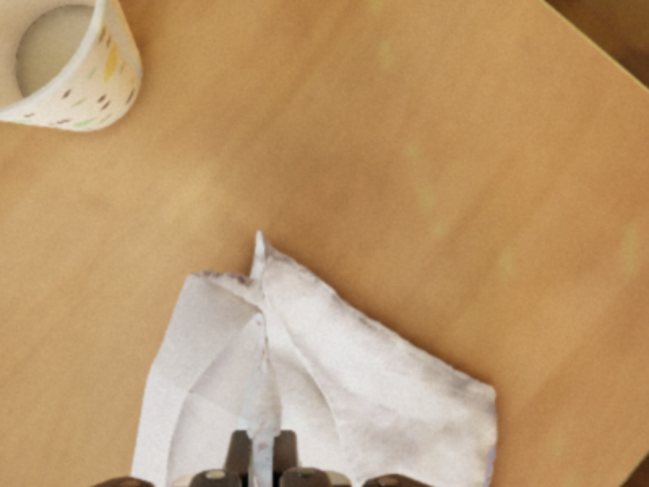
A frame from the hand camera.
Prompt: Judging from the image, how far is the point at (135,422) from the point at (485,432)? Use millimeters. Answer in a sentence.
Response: The real-world distance between the point at (135,422) and the point at (485,432) is approximately 168 mm.

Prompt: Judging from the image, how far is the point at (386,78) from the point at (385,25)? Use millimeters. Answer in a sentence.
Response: The real-world distance between the point at (386,78) and the point at (385,25) is approximately 26 mm.

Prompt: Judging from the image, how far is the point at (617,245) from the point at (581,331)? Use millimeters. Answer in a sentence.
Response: The real-world distance between the point at (617,245) and the point at (581,331) is approximately 45 mm.

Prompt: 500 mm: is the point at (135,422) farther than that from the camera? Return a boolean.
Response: False

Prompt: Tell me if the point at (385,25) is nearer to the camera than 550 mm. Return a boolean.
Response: True

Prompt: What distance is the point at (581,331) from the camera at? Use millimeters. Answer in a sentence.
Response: The point at (581,331) appears at a camera distance of 310 mm.

